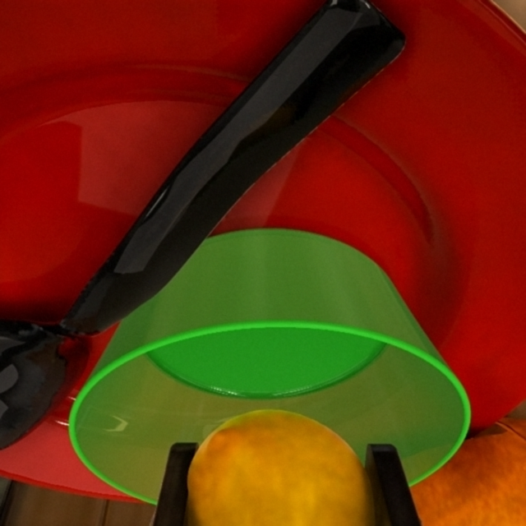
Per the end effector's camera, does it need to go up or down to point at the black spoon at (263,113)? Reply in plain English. In image space, the end effector points at the black spoon after moving up.
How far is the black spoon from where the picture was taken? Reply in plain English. From where the picture was taken, the black spoon is about 0.116 meters away.
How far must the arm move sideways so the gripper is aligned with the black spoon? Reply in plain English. Taken left-right from the claw, the black spoon is located 0.005 meters left.
